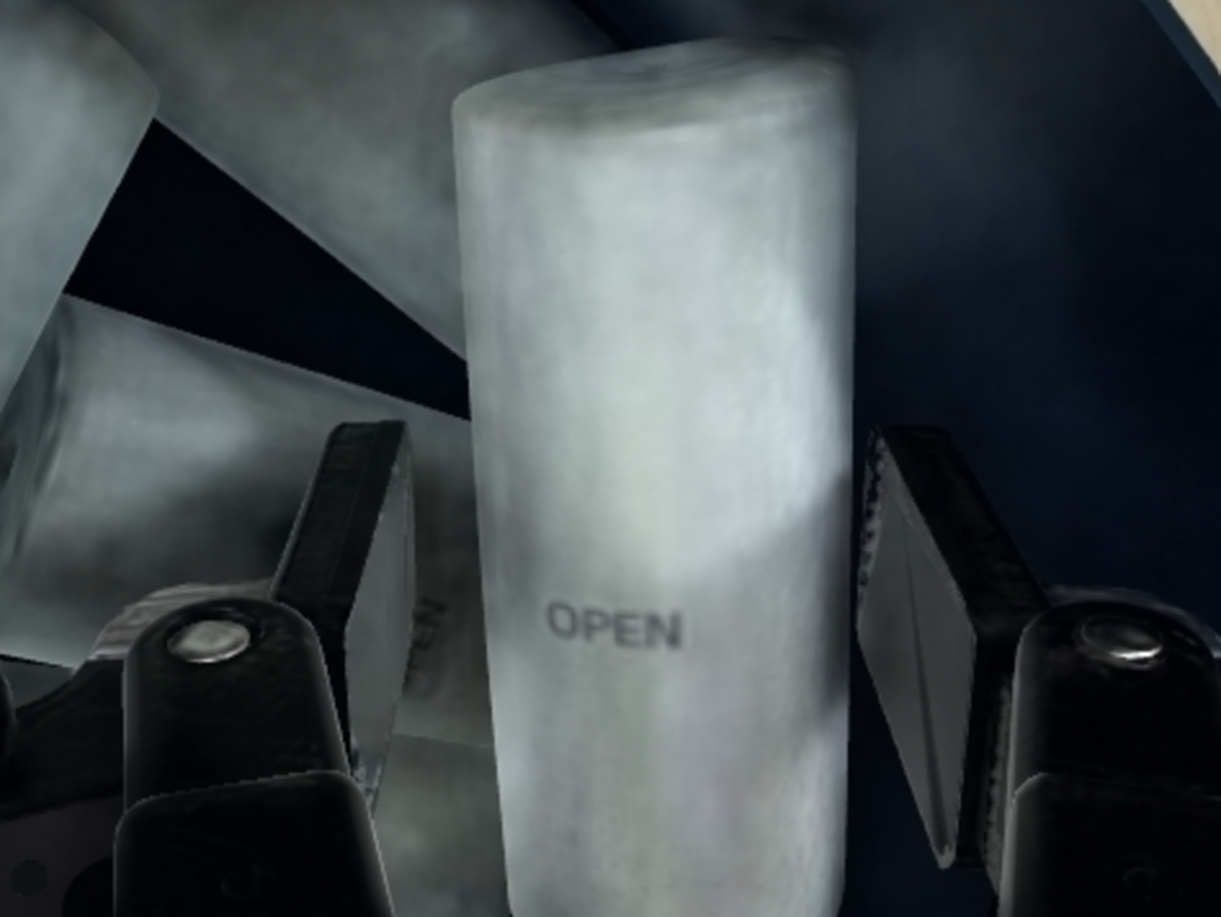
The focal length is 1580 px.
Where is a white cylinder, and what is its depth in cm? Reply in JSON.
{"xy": [696, 745], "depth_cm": 13.2}
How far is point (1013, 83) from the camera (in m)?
0.112
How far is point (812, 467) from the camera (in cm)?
12.8
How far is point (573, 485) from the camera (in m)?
0.125
